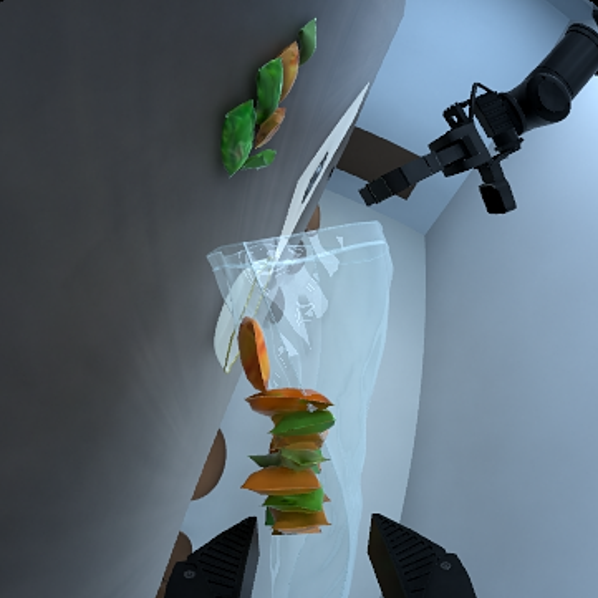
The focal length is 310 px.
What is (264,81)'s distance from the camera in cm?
14.8

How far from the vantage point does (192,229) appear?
17.3 cm

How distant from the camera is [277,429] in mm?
116

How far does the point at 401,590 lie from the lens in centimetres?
7.1

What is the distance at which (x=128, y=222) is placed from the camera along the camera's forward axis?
0.340 ft

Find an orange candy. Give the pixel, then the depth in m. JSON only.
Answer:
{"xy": [250, 343], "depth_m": 0.129}

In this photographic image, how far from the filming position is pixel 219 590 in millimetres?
73

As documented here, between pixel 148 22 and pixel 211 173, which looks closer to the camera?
pixel 148 22

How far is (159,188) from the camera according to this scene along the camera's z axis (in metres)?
0.116

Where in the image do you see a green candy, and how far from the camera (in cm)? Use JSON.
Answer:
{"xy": [267, 100], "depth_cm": 16.1}

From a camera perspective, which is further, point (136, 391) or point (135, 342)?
point (136, 391)

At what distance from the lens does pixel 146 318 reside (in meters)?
0.153

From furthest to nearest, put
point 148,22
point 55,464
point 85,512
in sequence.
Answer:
point 85,512 → point 55,464 → point 148,22

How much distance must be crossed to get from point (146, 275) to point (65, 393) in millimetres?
67

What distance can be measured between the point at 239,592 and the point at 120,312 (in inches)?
4.89

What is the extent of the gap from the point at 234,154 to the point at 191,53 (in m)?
0.076

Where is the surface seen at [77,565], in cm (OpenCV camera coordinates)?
(-14.2, 16.1, 10.4)

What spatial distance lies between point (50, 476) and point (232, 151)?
0.183 meters

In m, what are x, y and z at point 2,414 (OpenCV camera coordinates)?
(-0.087, 0.030, 0.056)

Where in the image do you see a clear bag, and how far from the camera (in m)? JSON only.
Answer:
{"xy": [338, 290], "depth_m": 0.133}
